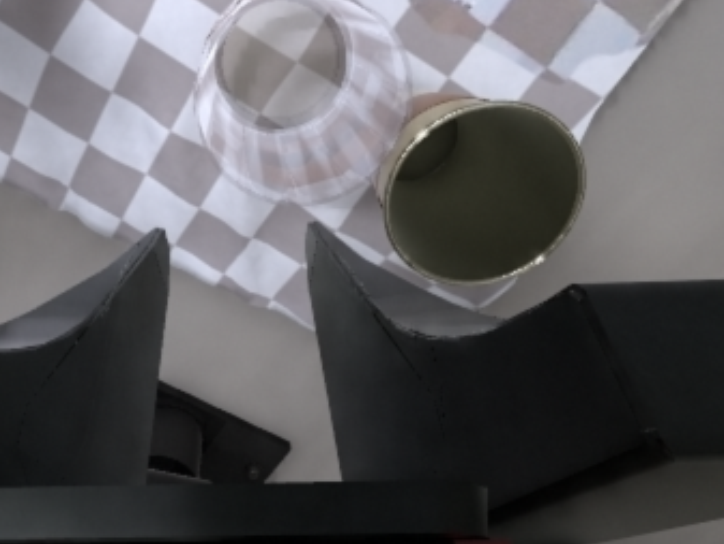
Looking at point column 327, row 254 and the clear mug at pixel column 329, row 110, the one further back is the clear mug at pixel column 329, row 110.
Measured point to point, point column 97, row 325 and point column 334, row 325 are 51 millimeters apart.
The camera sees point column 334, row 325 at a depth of 117 millimeters.
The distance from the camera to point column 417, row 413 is 70 millimeters.
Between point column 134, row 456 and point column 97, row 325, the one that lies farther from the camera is point column 134, row 456.
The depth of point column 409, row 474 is 77 millimeters.
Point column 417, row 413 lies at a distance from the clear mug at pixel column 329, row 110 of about 248 millimeters.
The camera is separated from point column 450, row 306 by 88 millimeters.
